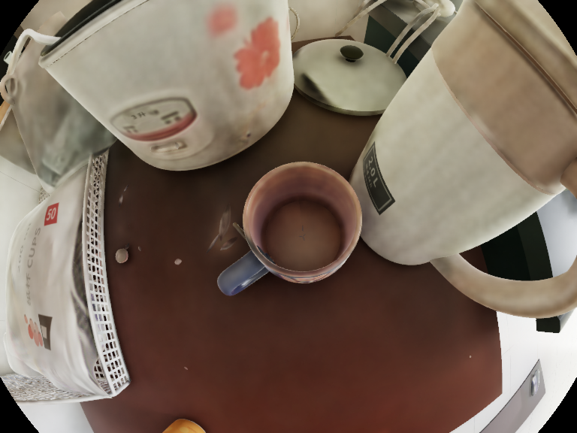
<question>Estimate how far from the lens the white floral rice cooker at <170, 98> is. Use cm.</question>
<answer>Around 14.2 cm.</answer>
<question>What distance separates the mug at <294, 209> from the camera in cm?</question>
<answer>24.5 cm or so.</answer>
<question>Which is the far one, point <116, 40> or point <386, 349>?</question>
<answer>Point <386, 349> is further away.</answer>
<question>Tell me the distance between the camera and the white wire rack at <123, 373>. Use cm.</question>
<answer>I'd say 19.2 cm.</answer>
<question>How far is the white cord at <436, 5> from me, looking through this camera in cm?</question>
<answer>20.0 cm or so.</answer>
<question>how about point <160, 303>, is it farther than 40 cm from the camera</question>
<answer>No.</answer>
